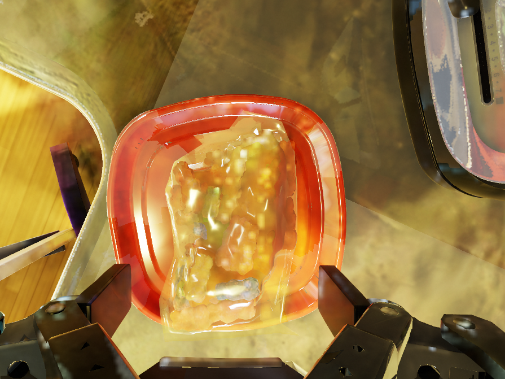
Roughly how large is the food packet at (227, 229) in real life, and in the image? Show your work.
Real size: about 13.2 cm
Edges: (226, 129), (229, 338)
Size in the image = sqrt((229 - 226)^2 + (338 - 129)^2) = 209 px
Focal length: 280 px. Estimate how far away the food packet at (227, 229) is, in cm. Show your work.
Distance = focal length * real size / size in the image = 280 * 13.2 / 209 = 17.7 cm
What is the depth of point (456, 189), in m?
0.176
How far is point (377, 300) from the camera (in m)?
0.101
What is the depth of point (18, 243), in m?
1.038
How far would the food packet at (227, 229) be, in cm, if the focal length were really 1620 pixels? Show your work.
Distance = focal length * real size / size in the image = 1620 * 13.2 / 209 = 102.3 cm
